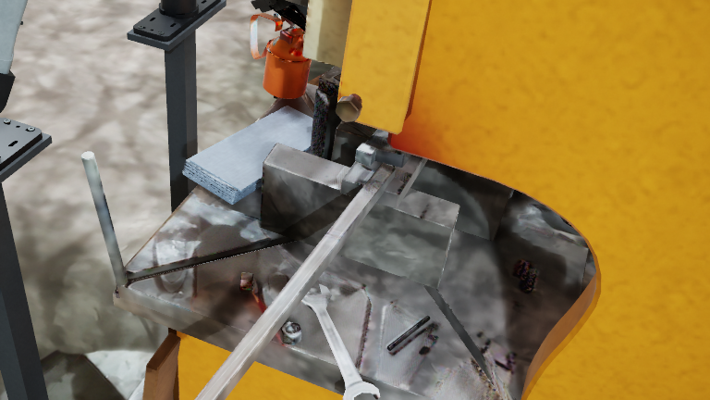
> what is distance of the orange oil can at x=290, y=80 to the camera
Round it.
117 cm
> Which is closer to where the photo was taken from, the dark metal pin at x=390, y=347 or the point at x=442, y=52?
The point at x=442, y=52
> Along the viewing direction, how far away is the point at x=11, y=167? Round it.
100 cm
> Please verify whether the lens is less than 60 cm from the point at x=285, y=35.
Nope
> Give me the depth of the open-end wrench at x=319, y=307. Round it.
89 cm
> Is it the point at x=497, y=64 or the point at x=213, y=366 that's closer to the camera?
The point at x=497, y=64
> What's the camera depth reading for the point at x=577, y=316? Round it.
75 cm
